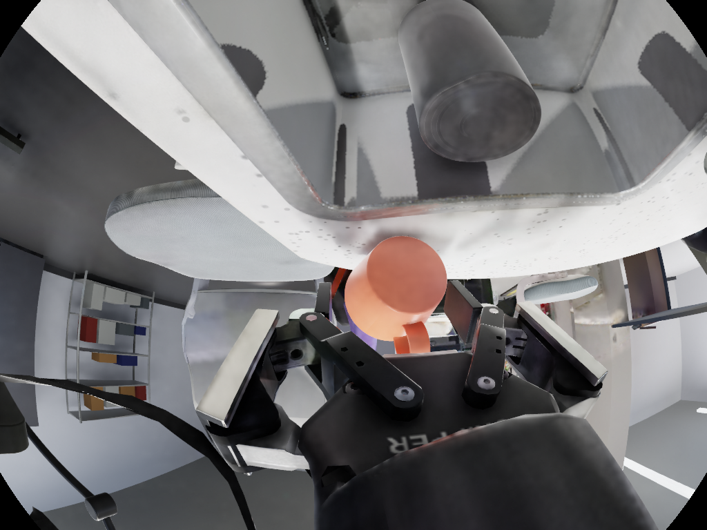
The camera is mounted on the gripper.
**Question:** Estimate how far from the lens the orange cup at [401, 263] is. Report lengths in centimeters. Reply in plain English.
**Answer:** The camera sees the orange cup at [401, 263] at a depth of 14.6 centimeters.

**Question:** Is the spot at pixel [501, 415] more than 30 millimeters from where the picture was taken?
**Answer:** Yes

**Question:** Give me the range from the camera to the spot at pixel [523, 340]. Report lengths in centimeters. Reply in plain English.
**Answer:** The distance from the camera to the spot at pixel [523, 340] is 11.5 centimeters.

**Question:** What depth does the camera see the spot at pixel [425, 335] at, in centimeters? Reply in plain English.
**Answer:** In this image, the depth of the spot at pixel [425, 335] is roughly 14.1 centimeters.

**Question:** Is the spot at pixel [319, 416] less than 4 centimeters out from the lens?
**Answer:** No

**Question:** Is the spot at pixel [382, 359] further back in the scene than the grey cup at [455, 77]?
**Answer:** Yes

